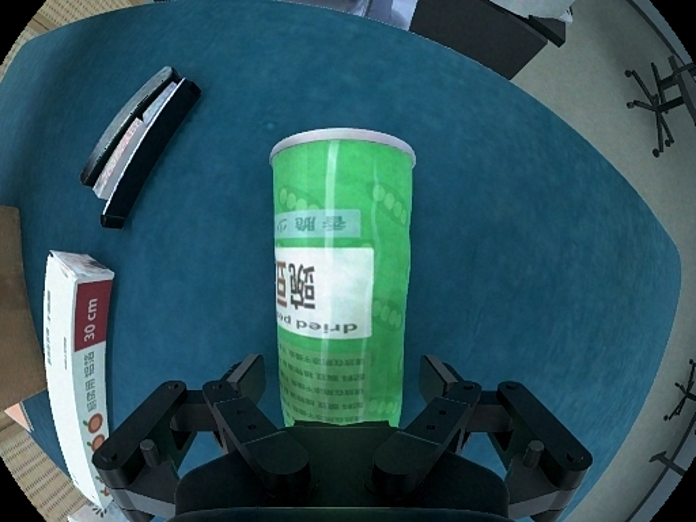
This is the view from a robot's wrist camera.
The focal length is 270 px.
(1) Distance of the green snack can at (345, 220) relative to the point at (197, 157)?
Solution: 133 millimetres
(2) I need to know: is the point at (177, 301) over 400 millimetres from the camera?
Solution: no
(3) Distance of the long white box at (67, 280) from the lens?
Solution: 119 millimetres
